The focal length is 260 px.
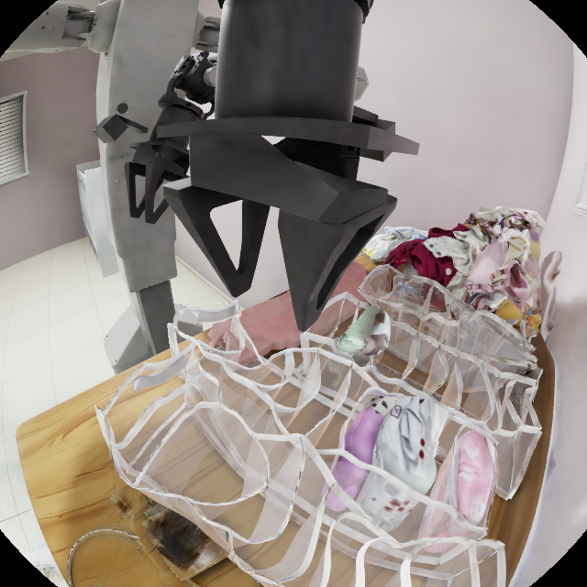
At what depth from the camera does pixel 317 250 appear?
0.076 m

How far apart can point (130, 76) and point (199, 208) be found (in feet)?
1.821

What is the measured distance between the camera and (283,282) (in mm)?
1453

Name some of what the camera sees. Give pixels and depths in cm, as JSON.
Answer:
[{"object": "cream garment", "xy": [523, 245], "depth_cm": 33.5}, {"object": "rolled green garment", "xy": [368, 336], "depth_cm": 23.6}, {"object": "white printed garment", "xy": [410, 429], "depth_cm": 15.5}, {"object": "pink garment", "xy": [521, 288], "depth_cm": 31.5}, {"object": "clear organizer", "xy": [313, 544], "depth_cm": 9.6}]

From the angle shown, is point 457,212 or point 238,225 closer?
point 457,212

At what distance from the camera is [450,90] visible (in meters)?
0.559

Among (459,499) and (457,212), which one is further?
(457,212)

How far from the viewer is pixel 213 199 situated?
0.376 ft

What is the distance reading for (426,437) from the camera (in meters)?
0.149

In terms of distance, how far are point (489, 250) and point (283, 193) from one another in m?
0.517

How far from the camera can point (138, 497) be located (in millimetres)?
149

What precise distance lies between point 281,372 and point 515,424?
0.270 m

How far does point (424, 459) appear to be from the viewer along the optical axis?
13.5cm

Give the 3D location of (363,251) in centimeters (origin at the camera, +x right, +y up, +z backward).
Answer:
(17.6, 10.5, -62.9)

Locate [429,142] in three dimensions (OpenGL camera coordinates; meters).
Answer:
(0.465, 0.515, -0.697)

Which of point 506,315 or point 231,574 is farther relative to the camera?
point 506,315

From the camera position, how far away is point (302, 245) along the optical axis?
0.258 ft

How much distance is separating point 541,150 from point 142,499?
1124 millimetres
